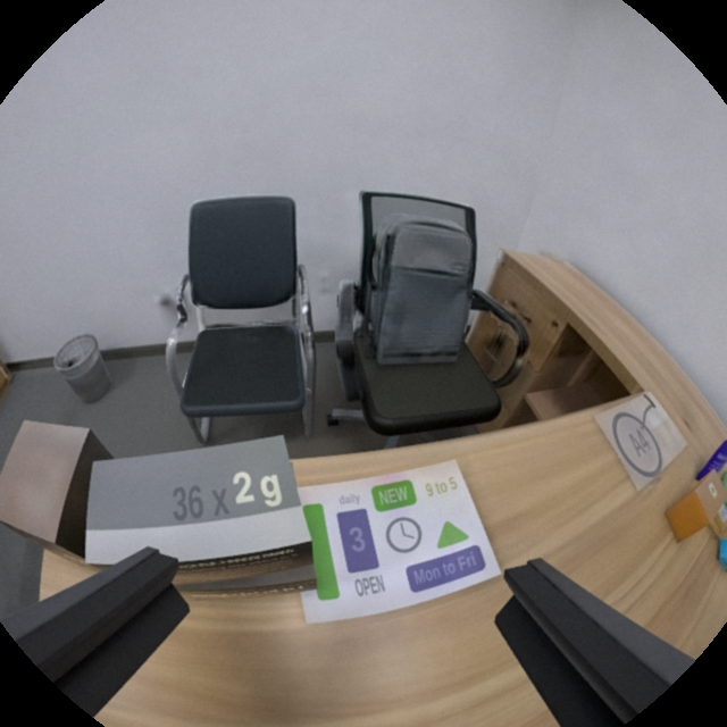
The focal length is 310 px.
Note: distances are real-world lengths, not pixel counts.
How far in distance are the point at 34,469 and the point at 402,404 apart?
2.761 ft

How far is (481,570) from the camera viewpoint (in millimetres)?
261

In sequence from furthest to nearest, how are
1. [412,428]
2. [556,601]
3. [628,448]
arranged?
1. [412,428]
2. [628,448]
3. [556,601]

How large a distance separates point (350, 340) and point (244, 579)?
0.66m

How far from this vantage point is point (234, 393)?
3.005ft

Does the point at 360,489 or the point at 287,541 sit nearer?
the point at 287,541

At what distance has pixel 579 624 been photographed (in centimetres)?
3.4

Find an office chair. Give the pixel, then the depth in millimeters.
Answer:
(468, 385), 980 millimeters

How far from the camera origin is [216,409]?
867 millimetres

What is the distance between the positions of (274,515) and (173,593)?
84 millimetres

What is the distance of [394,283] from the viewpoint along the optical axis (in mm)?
876

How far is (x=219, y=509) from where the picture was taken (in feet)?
0.45

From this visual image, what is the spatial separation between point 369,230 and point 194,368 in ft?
2.47

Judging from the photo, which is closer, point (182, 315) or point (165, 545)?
point (165, 545)

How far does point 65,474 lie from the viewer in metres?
0.14

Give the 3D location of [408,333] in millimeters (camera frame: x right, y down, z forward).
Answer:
(141, -95, 955)

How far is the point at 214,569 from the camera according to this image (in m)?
0.13

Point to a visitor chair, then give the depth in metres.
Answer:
[243, 374], 0.981 metres

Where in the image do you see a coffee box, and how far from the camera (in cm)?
[216, 532], 12.8 cm

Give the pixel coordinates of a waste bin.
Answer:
(73, 357)

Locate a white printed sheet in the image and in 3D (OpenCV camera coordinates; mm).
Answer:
[391,527], at (30, 179, 301)

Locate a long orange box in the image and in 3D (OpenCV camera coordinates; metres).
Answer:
(677, 510), at (0.535, 0.251, 0.280)

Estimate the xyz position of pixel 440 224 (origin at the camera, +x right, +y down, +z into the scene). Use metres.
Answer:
(0.237, -0.431, 0.865)
